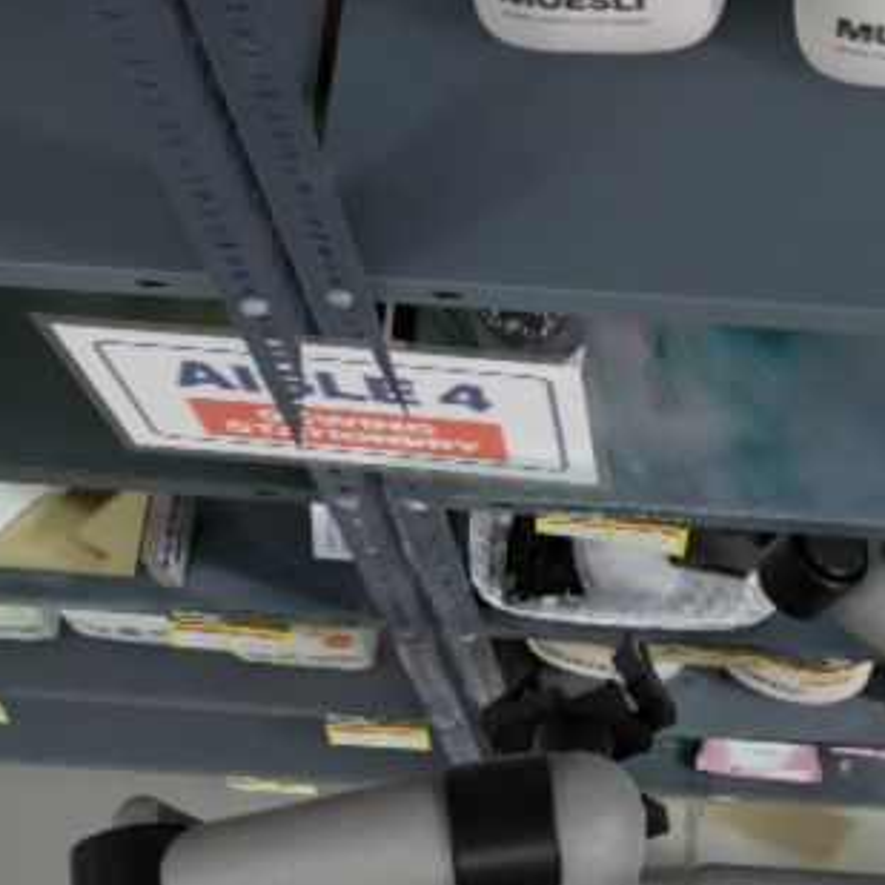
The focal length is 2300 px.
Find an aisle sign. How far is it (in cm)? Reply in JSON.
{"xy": [124, 373], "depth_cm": 134.8}
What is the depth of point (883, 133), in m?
1.203
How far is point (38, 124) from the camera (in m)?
1.226
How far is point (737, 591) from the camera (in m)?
1.911
